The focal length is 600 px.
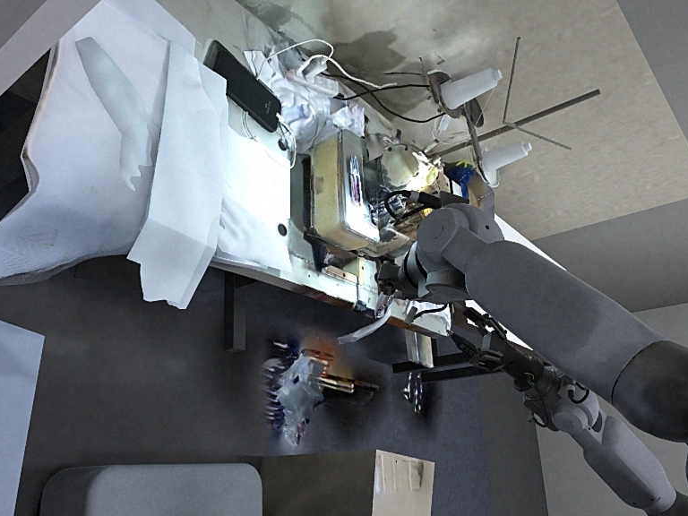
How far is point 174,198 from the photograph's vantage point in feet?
2.830

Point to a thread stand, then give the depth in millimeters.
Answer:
(435, 80), 1315 millimeters

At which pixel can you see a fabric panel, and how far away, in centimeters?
(140,141), 84.7 centimeters

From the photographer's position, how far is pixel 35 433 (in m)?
1.316

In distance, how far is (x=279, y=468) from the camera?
1776 millimetres

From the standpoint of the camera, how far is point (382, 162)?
114.3cm

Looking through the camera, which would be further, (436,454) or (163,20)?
(436,454)

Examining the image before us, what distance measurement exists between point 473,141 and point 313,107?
1.728 feet

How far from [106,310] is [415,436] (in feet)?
4.969

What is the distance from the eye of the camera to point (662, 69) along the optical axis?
58.92 inches

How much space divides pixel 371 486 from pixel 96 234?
1073mm

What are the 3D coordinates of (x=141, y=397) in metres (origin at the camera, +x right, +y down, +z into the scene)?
(-0.537, 0.369, 1.555)

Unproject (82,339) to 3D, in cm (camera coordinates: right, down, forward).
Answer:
(-65.4, 20.3, 146.3)

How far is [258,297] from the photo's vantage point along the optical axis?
2.006 meters

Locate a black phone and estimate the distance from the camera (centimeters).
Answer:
[246,87], 109.0 centimeters

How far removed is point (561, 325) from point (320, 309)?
1.772 metres

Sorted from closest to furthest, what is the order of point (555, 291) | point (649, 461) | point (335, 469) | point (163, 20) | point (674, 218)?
point (555, 291), point (163, 20), point (649, 461), point (335, 469), point (674, 218)

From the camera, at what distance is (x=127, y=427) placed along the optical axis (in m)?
1.502

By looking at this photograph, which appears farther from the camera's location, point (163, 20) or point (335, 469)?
point (335, 469)

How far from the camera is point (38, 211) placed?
28.94 inches
